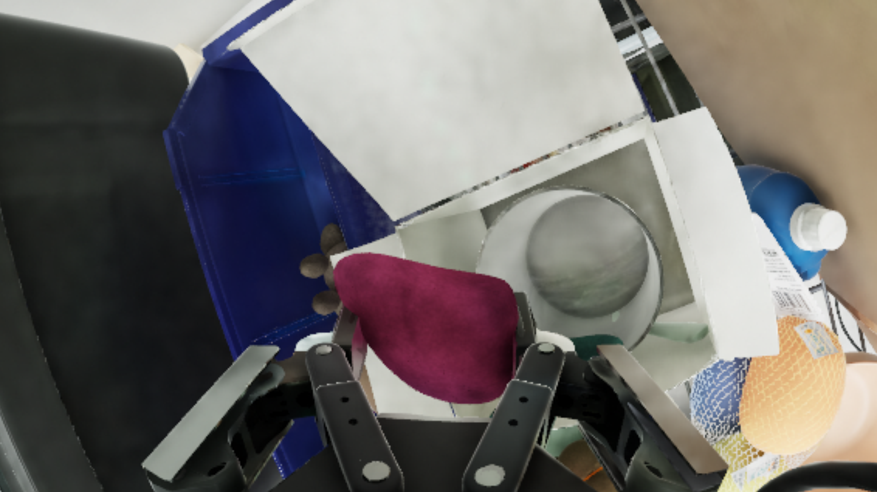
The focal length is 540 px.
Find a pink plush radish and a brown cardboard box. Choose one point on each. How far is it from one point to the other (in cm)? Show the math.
Pink plush radish: at (403, 316), depth ≈ 17.2 cm
Brown cardboard box: at (811, 39), depth ≈ 18.3 cm
Difference across the image ≈ 19.8 cm
Depth difference = 18.3 - 17.2 = 1.1 cm
Distance = √(difference across the image² + depth difference²) = √(19.8² + 1.1²) = 19.8 cm
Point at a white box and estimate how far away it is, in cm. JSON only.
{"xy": [459, 45], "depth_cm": 21.0}
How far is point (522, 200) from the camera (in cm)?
30.3
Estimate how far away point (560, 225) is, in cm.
38.4
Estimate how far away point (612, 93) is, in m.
0.228
